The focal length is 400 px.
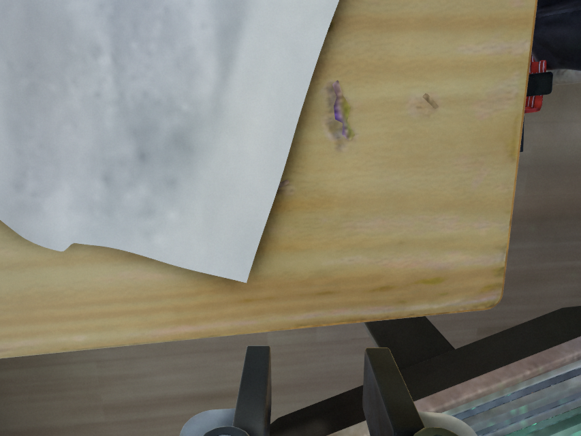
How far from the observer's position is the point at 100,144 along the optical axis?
0.159 metres

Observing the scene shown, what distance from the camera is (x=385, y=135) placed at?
0.176m

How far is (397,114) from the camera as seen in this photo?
0.174m

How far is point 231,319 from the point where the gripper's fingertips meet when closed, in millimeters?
76

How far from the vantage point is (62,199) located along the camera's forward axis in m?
0.164

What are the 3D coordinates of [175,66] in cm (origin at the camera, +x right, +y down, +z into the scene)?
(-4.4, -5.8, 15.4)

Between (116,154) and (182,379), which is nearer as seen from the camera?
(116,154)

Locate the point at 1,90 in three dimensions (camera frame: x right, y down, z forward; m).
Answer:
(-0.108, -0.047, 0.149)

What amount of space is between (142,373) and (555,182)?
139.9 centimetres

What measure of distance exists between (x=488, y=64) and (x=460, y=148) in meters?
0.037

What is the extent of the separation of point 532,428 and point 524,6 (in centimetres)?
61.0

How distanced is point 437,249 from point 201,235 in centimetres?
11.1

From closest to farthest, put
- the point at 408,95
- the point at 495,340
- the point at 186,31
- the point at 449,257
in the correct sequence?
the point at 186,31 < the point at 408,95 < the point at 449,257 < the point at 495,340

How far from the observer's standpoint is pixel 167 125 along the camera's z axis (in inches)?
6.27

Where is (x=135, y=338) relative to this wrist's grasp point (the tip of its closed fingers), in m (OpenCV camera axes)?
(-0.080, 0.008, 0.063)

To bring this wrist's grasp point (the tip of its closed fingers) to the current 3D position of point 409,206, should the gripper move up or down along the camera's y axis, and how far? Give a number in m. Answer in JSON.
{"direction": "up", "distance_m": 0.053}

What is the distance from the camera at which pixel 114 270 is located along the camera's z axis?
0.581ft

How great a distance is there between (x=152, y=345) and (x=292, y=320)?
1.153 meters

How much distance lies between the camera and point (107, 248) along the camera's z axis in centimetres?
17.4

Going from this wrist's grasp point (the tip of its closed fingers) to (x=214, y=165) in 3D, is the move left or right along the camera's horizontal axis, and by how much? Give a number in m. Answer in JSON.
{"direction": "left", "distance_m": 0.039}

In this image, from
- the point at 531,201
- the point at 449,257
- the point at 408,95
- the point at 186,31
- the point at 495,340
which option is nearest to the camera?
the point at 186,31

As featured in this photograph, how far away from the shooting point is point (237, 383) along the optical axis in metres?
1.290

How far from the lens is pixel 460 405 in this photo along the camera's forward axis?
54.8 cm

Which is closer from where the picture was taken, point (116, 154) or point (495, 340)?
point (116, 154)

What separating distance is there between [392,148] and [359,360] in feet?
4.150

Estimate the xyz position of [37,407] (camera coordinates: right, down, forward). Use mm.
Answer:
(-774, 581, 1224)

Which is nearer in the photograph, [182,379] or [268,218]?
[268,218]
